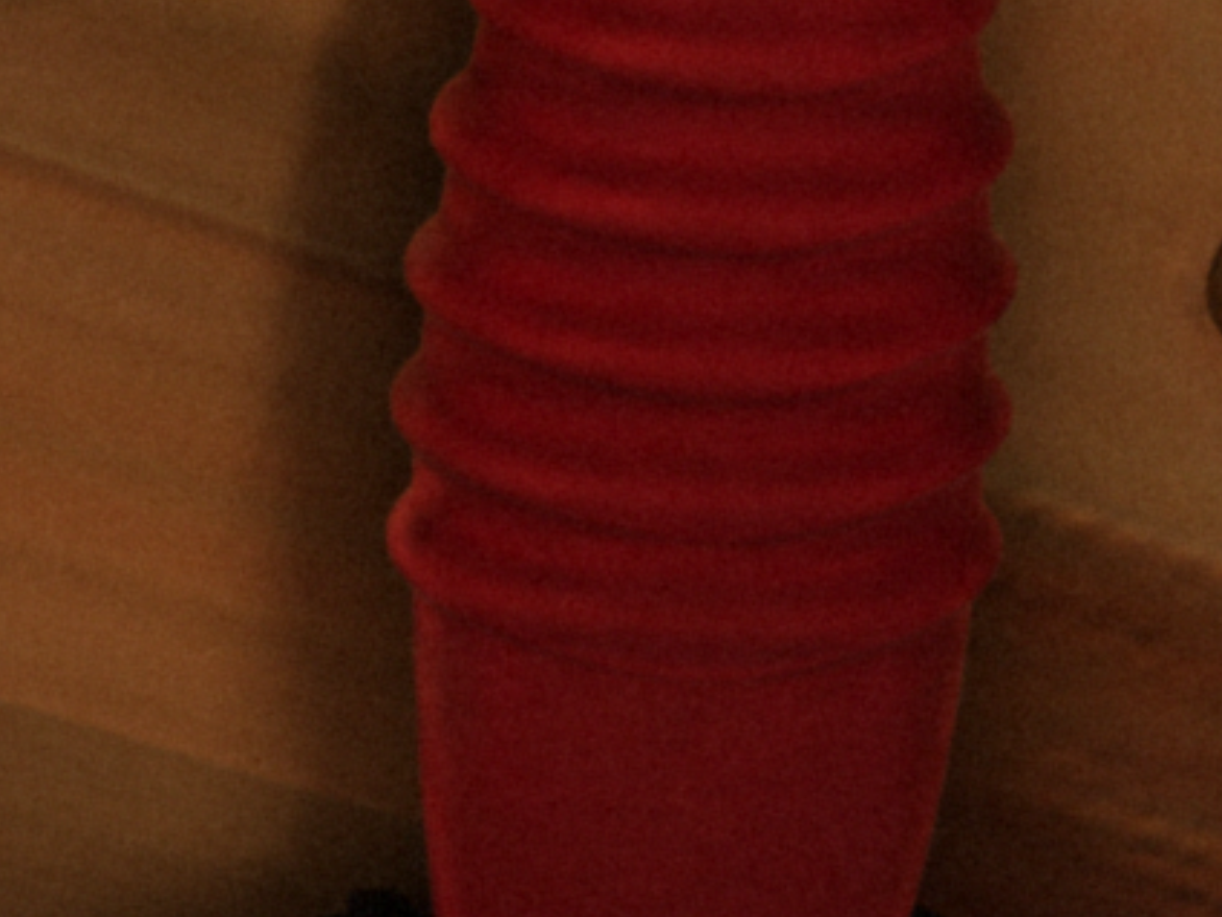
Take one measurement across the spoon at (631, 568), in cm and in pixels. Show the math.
True span ≈ 2.4 cm
Edges: (395, 563), (993, 577)
Span in pixels = √((993 - 395)² + (577 - 563)²) = 598 px
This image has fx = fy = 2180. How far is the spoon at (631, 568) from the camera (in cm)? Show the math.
Distance = focal length × true span / span in pixels = 2180 × 2.4 / 598 = 8.7 cm
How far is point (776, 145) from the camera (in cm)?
7.6
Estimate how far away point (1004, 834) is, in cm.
11.7
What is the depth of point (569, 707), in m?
0.085
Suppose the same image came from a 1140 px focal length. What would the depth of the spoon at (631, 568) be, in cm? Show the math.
Distance = focal length × true span / span in pixels = 1140 × 2.4 / 598 = 4.6 cm
